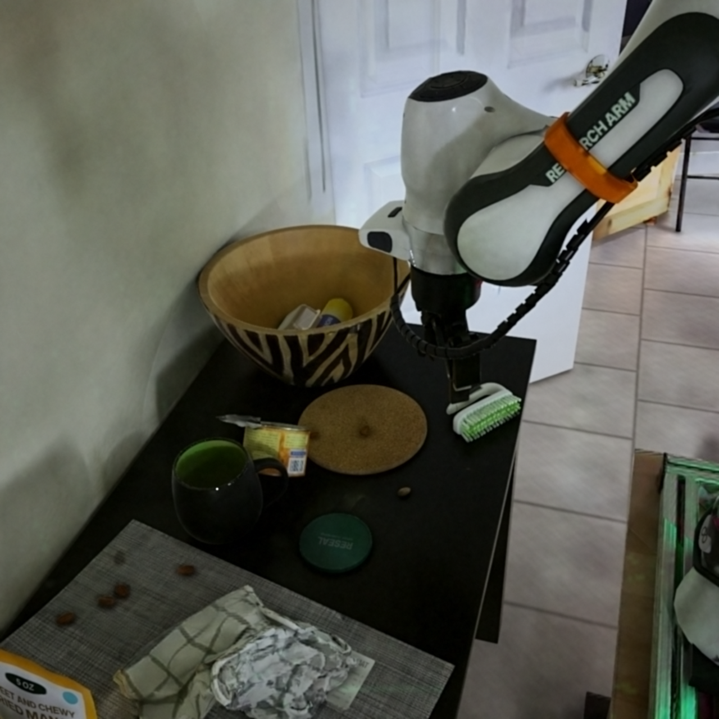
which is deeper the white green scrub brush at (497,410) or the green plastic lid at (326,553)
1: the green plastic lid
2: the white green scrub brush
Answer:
2: the white green scrub brush
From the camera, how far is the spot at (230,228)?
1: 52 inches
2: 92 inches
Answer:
1: 52 inches
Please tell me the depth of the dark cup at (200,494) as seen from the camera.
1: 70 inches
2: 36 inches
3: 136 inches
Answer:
2: 36 inches
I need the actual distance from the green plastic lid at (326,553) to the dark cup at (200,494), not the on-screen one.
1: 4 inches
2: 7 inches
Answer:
2: 7 inches
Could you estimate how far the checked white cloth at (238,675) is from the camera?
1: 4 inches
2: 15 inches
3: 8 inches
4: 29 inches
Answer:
4: 29 inches
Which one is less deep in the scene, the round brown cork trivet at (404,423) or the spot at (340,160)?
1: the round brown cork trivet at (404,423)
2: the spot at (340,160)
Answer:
1: the round brown cork trivet at (404,423)
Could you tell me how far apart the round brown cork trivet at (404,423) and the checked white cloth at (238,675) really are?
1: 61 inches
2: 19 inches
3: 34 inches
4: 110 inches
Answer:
2: 19 inches
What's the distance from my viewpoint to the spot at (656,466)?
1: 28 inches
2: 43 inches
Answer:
2: 43 inches
